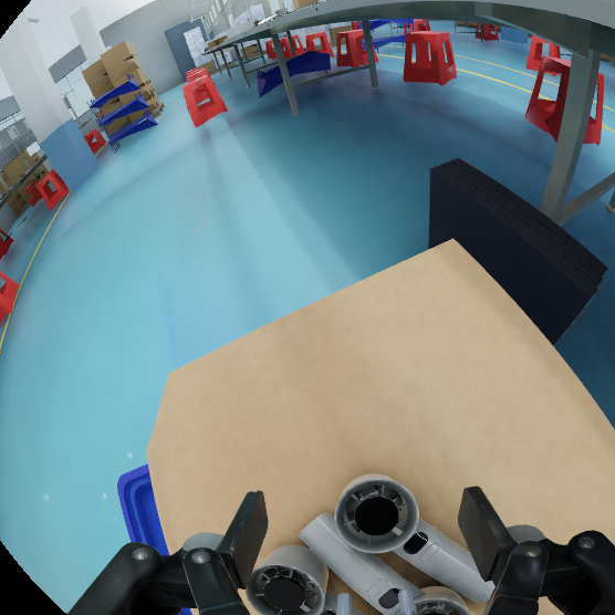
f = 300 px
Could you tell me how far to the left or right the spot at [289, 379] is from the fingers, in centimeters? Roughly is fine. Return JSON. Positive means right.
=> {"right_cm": -7}
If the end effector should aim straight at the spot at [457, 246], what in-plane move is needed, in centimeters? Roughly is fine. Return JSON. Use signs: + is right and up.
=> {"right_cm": 13, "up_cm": 15}
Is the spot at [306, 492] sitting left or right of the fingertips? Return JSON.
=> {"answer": "left"}
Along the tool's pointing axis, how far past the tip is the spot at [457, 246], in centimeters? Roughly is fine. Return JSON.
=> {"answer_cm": 27}
